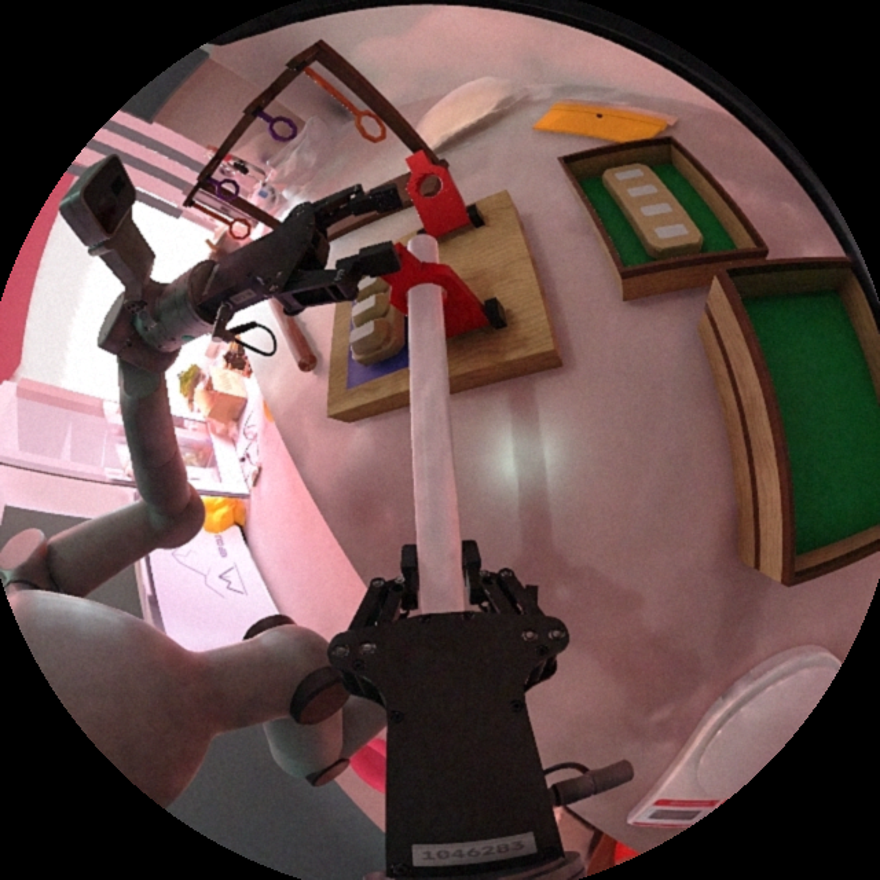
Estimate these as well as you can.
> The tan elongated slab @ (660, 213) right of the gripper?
Yep
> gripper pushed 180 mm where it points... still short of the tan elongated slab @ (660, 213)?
Nope
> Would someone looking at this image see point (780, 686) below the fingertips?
Yep
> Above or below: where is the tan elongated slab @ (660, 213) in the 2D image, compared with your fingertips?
Above
